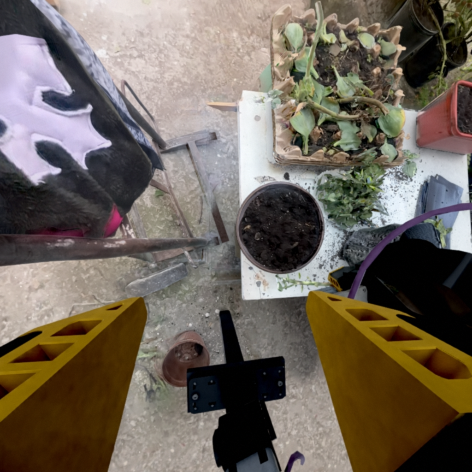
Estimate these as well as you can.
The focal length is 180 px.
The planar move that aligns the end effector with the surface at (222, 426) is one centimetre left and twenty-nine centimetres down.
To grasp the green cutting at (279, 287), the jaws have to slide right.
Laterally, the surface at (299, 227) lies away from the gripper tips by thirteen centimetres right.
The forward offset of the green cutting at (279, 287) from the gripper's fingertips along the tool axis is nineteen centimetres.
